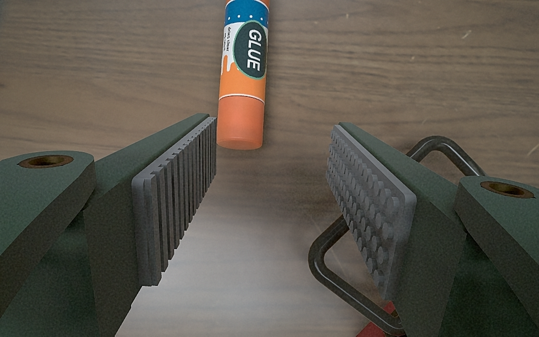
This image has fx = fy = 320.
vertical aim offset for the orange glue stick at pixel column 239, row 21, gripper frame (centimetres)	up by 5.4
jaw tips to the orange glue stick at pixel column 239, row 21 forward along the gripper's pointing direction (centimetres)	8.7
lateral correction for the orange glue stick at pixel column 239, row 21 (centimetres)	left by 2.0
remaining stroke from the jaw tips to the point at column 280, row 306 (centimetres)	3.9
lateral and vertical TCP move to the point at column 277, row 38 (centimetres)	right by 0.3 and up by 4.7
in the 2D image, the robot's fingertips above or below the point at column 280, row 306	above
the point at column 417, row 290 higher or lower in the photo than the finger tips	lower
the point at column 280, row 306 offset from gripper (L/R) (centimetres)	right by 0.5
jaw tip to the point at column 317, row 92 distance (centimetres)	10.4
